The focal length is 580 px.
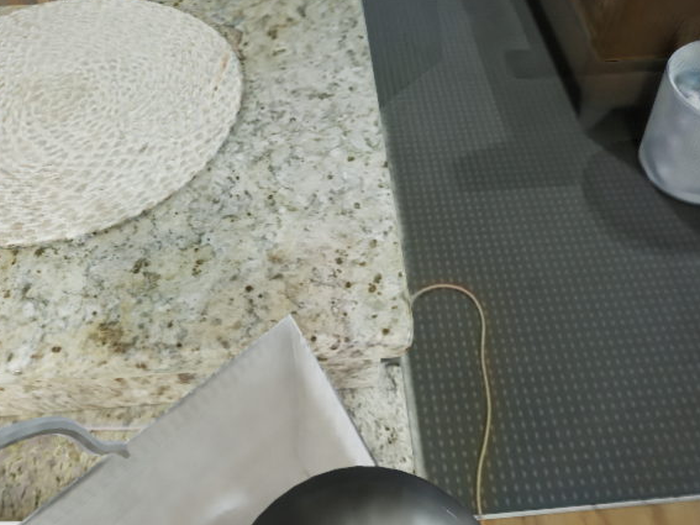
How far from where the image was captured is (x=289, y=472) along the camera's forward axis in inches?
15.83

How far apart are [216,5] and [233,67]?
0.129 meters

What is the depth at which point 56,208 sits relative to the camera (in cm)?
53.1

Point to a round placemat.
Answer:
[111, 104]

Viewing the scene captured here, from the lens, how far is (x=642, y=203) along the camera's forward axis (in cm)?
176.6

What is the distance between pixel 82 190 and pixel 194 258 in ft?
0.450

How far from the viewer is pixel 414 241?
1.700 metres

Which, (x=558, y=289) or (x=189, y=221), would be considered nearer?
(x=189, y=221)

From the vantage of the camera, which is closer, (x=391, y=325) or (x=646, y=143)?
(x=391, y=325)

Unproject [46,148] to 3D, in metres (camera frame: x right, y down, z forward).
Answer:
(-0.299, -0.112, 0.573)

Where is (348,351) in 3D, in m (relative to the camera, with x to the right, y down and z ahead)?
(-0.001, 0.070, 0.462)

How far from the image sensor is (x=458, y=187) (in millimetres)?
1813

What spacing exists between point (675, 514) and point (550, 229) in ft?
2.614

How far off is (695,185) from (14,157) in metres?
1.761

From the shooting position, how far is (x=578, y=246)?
5.515 ft

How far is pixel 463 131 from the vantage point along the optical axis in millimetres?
1948

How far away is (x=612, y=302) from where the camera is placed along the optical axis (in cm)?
157.7

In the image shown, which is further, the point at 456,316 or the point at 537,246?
the point at 537,246
